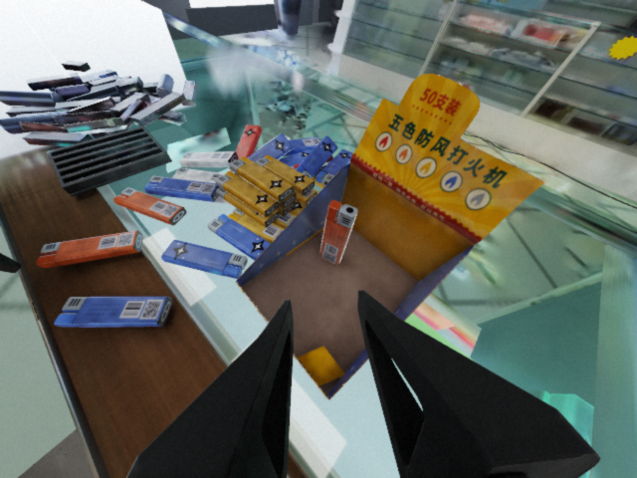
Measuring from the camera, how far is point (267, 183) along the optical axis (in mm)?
236

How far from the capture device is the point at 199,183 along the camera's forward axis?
261 mm

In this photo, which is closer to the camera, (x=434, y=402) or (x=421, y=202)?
(x=434, y=402)

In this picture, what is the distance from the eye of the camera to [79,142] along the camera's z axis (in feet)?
1.02

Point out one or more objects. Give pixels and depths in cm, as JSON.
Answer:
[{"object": "blue lighter", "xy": [180, 256], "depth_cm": 21.6}, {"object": "orange lighter", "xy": [331, 253], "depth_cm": 22.3}]

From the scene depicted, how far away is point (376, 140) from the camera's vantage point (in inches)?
7.47

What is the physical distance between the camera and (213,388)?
54 mm

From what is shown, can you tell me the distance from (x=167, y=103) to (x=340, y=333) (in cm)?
47.2

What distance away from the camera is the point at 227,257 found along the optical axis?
0.22 metres

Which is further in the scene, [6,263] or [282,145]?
[282,145]

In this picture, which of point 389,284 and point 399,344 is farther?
point 389,284

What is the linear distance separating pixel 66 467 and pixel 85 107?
3.151 ft

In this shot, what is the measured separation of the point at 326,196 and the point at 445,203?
0.354ft

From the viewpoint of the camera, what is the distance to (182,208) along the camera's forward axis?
0.25m

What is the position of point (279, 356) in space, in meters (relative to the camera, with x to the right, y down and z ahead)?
(-0.014, 0.042, 0.076)

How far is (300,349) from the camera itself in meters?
0.19

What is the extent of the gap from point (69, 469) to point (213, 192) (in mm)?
974

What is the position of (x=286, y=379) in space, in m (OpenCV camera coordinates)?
(-0.014, 0.060, 0.089)
